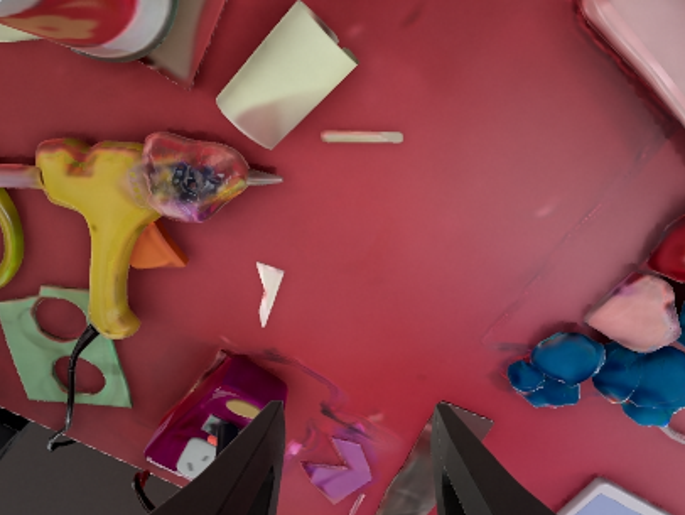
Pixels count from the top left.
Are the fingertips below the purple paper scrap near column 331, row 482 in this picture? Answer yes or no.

No

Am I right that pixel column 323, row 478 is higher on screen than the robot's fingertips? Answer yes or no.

No

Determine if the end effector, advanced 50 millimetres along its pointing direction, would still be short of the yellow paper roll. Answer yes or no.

Yes

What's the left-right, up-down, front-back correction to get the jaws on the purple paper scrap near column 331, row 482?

Left 23 millimetres, down 218 millimetres, forward 143 millimetres

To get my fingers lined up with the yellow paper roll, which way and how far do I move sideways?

Left 38 millimetres

